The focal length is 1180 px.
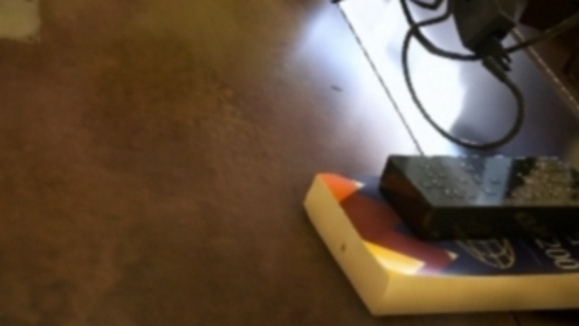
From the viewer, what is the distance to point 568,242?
0.712 m

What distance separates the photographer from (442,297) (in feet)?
2.130

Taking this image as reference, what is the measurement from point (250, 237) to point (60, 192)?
11.0cm

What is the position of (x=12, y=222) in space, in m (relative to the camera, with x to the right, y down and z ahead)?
(-0.146, 0.031, 0.631)

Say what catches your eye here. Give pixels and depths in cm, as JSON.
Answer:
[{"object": "remote control", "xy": [439, 187], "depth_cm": 67.4}, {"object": "paperback book", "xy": [397, 262], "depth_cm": 64.0}]

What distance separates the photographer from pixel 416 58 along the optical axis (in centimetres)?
100.6

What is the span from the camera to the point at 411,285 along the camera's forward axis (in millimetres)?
634

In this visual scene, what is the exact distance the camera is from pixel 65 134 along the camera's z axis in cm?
72.4

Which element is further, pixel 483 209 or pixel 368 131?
pixel 368 131

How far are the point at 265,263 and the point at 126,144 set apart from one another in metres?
0.133

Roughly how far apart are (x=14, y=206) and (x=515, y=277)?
11.03 inches

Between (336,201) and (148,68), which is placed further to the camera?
(148,68)

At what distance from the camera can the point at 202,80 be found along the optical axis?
0.840 metres

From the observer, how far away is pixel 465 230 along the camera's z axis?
0.673 m

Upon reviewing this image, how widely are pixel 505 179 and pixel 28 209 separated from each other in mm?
278

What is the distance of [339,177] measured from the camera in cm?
70.7

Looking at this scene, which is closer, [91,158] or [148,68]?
[91,158]

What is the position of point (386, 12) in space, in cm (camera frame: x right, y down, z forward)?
(9.0, -13.9, 108.6)
